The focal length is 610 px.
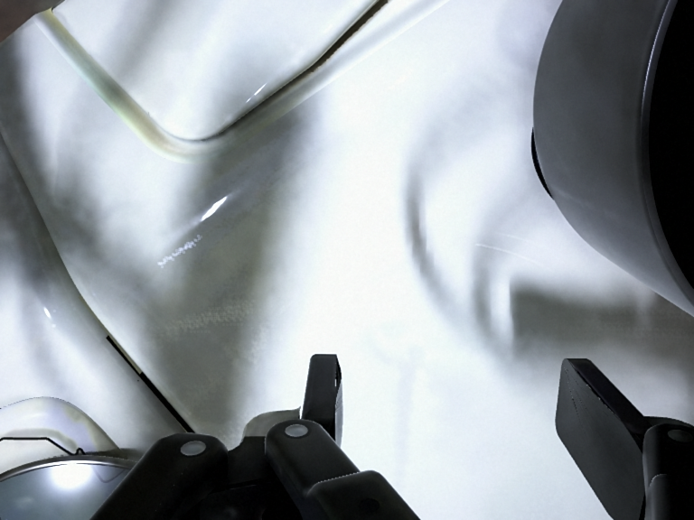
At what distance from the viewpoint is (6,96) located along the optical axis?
35.1 centimetres

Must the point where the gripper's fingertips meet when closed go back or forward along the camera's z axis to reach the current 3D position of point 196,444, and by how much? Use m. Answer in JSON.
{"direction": "back", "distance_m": 0.058}

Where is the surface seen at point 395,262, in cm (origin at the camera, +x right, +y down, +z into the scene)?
(2.5, 0.1, 31.6)

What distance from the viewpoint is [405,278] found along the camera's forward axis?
0.32m

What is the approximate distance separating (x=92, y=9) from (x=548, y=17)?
246 millimetres

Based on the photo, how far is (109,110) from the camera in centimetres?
32.9

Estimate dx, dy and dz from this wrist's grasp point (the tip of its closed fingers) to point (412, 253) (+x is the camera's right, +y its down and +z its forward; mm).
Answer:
(8, -37, 148)

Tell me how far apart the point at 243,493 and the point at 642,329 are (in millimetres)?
285

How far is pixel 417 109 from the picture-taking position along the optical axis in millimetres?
296

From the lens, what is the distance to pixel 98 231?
32.2cm

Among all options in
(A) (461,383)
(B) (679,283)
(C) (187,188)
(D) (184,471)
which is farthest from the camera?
(A) (461,383)

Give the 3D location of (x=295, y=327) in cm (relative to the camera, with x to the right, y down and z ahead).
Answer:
(-2.7, 3.6, 32.4)

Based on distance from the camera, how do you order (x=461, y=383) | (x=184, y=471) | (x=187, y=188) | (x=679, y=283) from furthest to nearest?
(x=461, y=383) → (x=187, y=188) → (x=679, y=283) → (x=184, y=471)

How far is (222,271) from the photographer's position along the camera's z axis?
316 mm

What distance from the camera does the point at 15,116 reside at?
346mm

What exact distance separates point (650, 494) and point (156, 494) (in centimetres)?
7.8

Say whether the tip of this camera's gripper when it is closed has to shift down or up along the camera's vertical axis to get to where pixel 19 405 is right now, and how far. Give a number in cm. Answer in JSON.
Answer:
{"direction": "down", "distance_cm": 4.5}

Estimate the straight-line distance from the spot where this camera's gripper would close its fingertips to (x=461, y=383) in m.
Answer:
0.18

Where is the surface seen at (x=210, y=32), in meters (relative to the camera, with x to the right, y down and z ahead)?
(-0.071, -0.119, 0.318)

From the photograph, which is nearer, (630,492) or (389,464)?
(630,492)

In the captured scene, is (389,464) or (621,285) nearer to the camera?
(621,285)

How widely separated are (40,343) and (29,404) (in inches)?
1.35

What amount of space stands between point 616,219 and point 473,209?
10.1cm

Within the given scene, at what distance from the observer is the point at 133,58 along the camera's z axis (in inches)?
12.92

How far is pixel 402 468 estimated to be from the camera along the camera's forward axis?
350mm

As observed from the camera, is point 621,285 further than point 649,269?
Yes

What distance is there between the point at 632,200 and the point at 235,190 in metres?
0.19
